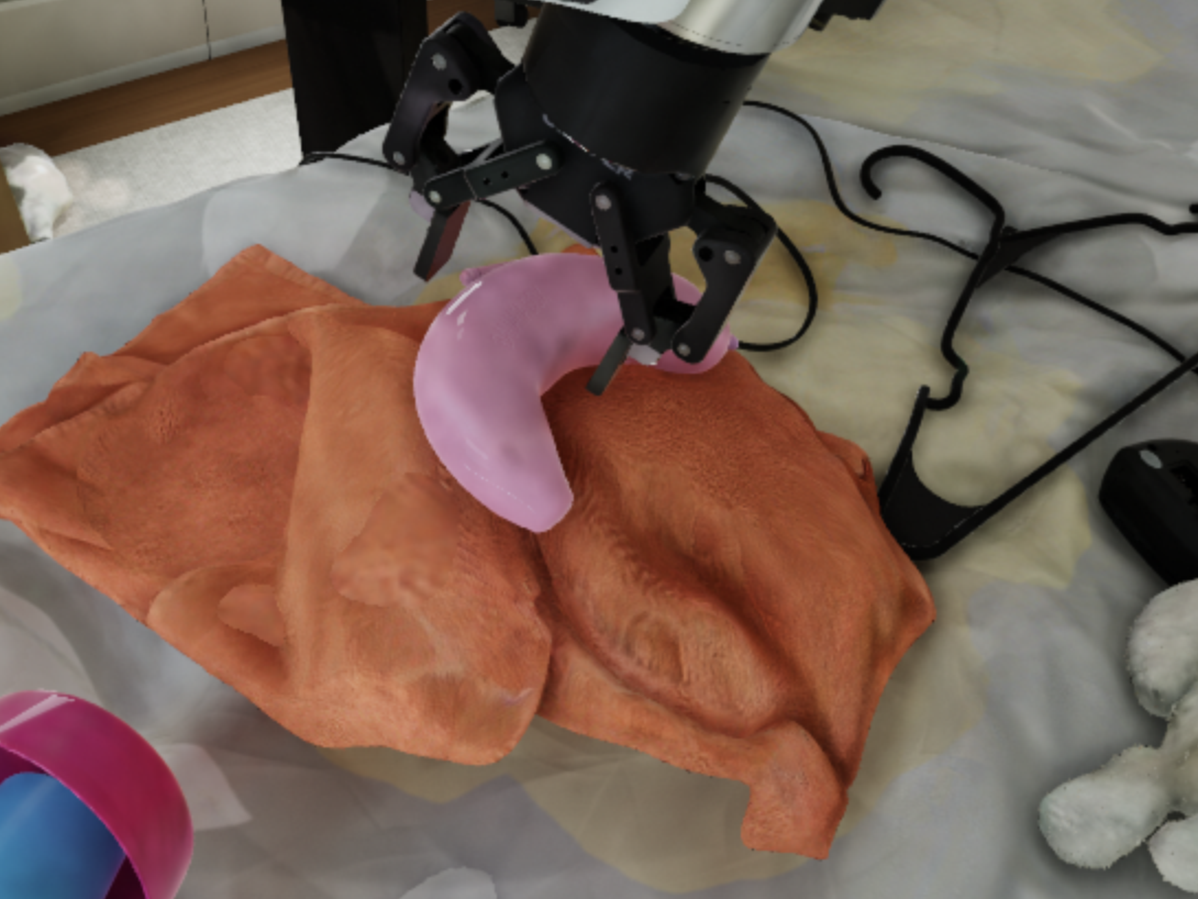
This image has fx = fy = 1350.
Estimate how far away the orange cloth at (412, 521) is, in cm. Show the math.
Actual span ≈ 44.6 cm
Edges: (2, 424), (914, 640)
Span in the image = √((914 − 2)² + (640 − 424)²) = 937 px
Depth = focal length × actual span / span in the image = 1350 × 44.6 / 937 = 64.3 cm
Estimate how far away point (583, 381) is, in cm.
58.9
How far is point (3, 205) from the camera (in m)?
1.595
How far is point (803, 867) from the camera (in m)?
0.590
